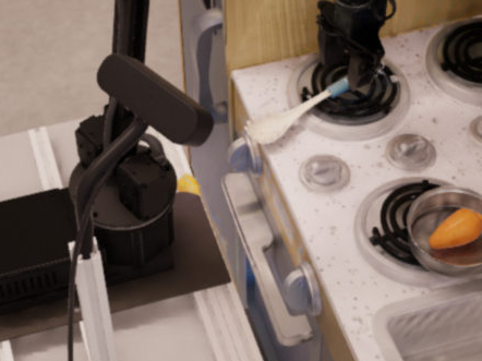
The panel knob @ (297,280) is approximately 0.03 m in width.
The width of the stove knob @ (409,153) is 0.04 m.
